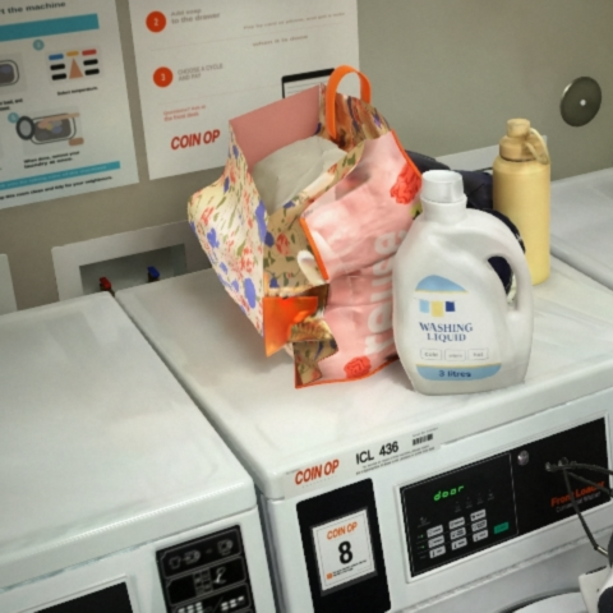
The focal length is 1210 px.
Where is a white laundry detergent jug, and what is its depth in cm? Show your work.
Pixel: (451, 293)
Edges: (462, 199), (462, 394)
Apparent size = 394 - 199 = 195 px
Actual size ≈ 26.9 cm
Distance from the camera = focal length × actual size / apparent size = 1210 × 26.9 / 195 = 166.9 cm
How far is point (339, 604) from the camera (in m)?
1.567
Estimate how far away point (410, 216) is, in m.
1.616
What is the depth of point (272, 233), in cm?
162.2
